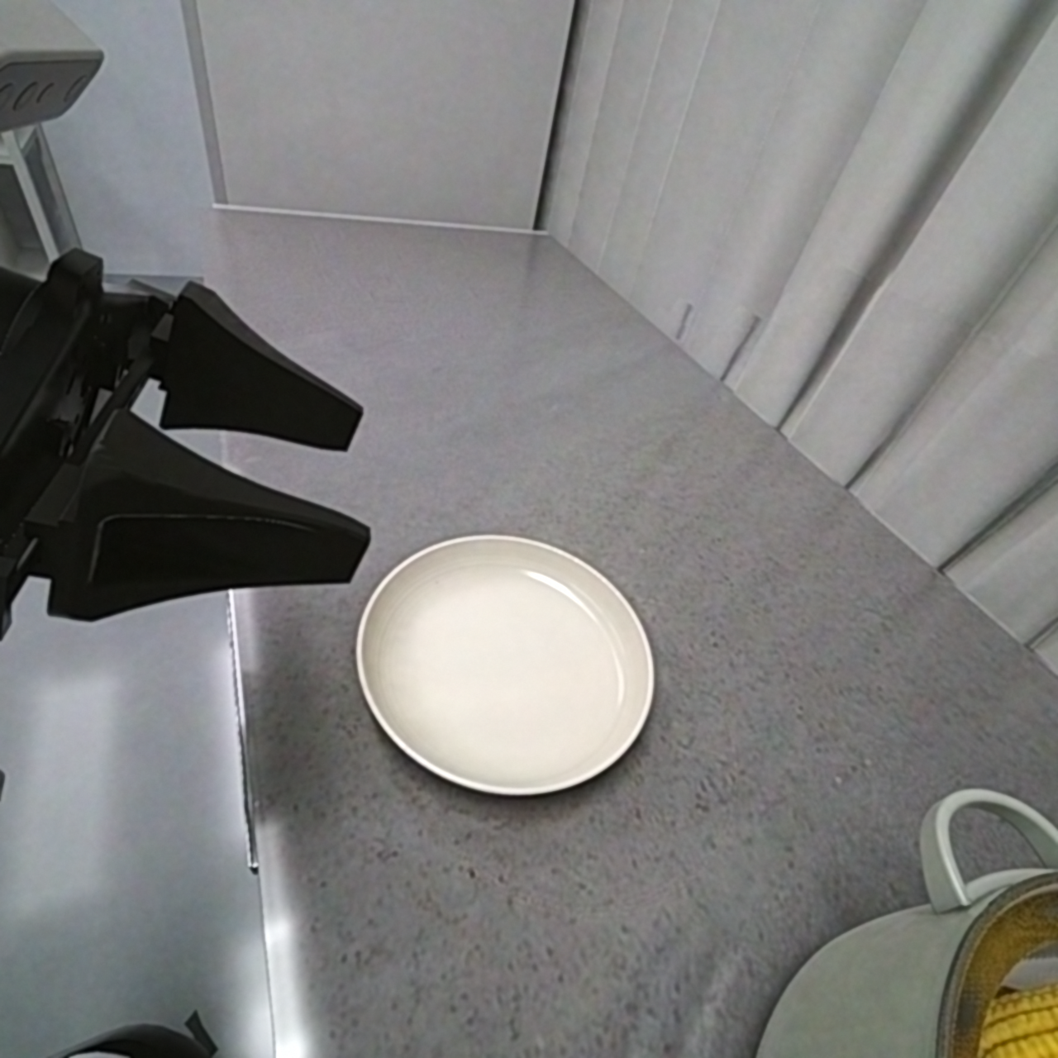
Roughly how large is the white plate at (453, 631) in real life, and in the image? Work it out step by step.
Real span ≈ 19.7 cm
Edge pixels: (358, 664), (652, 664)
Apparent span = 652 - 358 = 294 px
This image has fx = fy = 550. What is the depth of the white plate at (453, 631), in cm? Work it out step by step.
Distance from the camera = focal length · real span / apparent span = 550 · 19.7 / 294 = 36.9 cm
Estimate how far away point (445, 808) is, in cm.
31.4
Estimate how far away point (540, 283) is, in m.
0.944
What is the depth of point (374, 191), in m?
1.010
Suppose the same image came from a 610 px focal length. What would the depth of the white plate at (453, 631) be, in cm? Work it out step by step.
Distance from the camera = focal length · real span / apparent span = 610 · 19.7 / 294 = 40.9 cm
